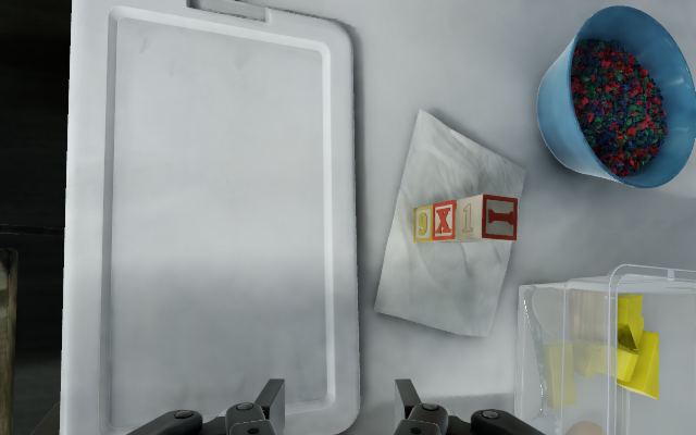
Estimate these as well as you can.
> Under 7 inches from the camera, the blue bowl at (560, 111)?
no
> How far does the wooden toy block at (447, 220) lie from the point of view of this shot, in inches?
12.1 inches
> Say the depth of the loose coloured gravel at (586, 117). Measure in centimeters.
38.9 centimeters
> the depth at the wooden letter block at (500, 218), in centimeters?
27.6 centimeters
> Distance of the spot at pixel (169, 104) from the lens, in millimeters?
289 millimeters
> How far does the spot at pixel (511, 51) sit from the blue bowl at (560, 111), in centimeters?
9.1 centimeters
